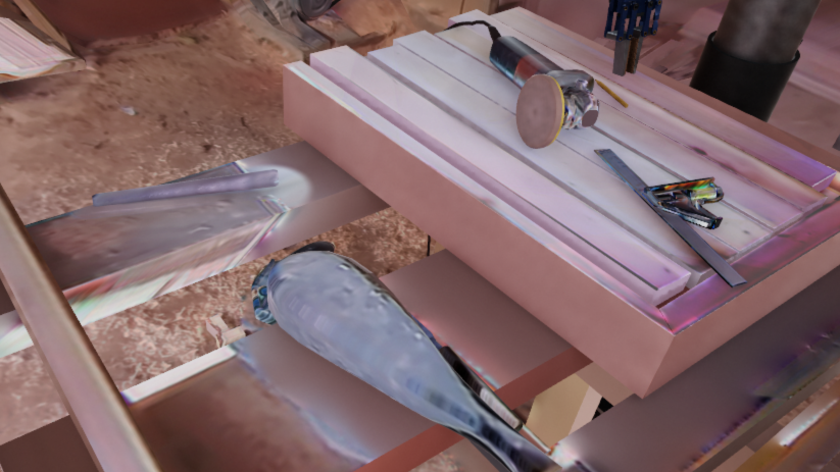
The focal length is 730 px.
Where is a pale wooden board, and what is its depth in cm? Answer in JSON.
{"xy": [669, 98], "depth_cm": 118.9}
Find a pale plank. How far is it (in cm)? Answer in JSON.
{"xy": [459, 64], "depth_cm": 123.5}
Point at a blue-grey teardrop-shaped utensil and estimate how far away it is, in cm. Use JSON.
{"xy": [365, 326], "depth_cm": 86.0}
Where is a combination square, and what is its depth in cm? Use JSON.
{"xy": [668, 208], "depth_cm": 95.3}
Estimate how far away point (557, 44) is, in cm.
131.2
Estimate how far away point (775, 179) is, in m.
1.03
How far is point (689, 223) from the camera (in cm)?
94.9
